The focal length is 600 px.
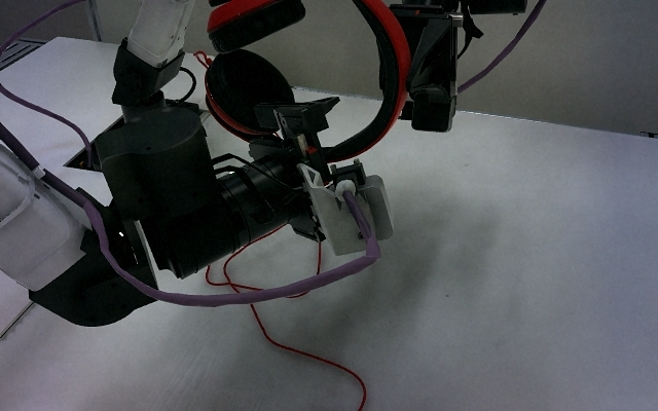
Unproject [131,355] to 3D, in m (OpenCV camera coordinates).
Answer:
(-0.197, 0.149, 0.597)

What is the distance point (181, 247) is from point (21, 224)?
4.11 inches

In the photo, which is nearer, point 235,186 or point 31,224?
point 31,224

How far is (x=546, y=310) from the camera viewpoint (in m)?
0.639

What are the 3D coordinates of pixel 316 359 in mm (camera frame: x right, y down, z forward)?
(-13, 150, 586)

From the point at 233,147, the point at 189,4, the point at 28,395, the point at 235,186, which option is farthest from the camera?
the point at 233,147

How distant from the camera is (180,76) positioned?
3.515ft

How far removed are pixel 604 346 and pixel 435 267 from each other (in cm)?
19.2

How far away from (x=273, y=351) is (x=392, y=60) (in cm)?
30.6

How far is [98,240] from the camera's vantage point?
39.5cm

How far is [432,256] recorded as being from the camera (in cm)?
70.8

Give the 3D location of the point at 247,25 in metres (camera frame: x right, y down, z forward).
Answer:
(-0.068, -0.151, 0.500)

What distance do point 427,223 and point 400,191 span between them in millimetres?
73

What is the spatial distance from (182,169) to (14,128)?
673mm

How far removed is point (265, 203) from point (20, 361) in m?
0.337

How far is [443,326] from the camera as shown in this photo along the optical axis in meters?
0.623

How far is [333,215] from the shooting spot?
41.2 centimetres

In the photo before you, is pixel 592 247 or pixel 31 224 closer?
pixel 31 224

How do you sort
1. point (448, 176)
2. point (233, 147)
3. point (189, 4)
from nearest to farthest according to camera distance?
point (189, 4) → point (448, 176) → point (233, 147)

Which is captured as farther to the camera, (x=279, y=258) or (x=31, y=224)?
(x=279, y=258)

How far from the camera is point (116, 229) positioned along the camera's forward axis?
17.39 inches

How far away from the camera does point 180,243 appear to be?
0.427 metres

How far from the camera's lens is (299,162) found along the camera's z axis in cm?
45.2
